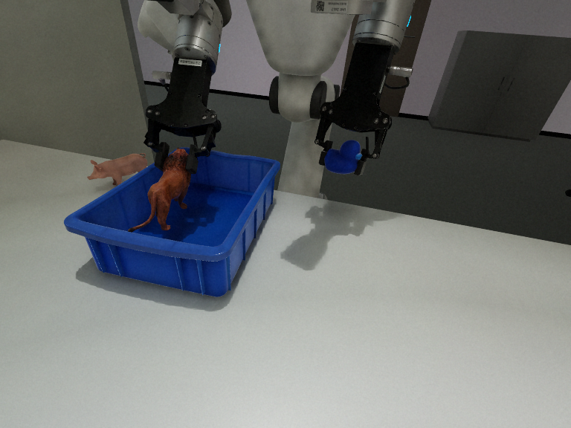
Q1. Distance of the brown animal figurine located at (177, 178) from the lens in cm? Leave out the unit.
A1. 32.9

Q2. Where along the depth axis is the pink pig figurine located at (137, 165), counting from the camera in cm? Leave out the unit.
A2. 48.4

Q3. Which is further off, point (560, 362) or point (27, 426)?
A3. point (560, 362)

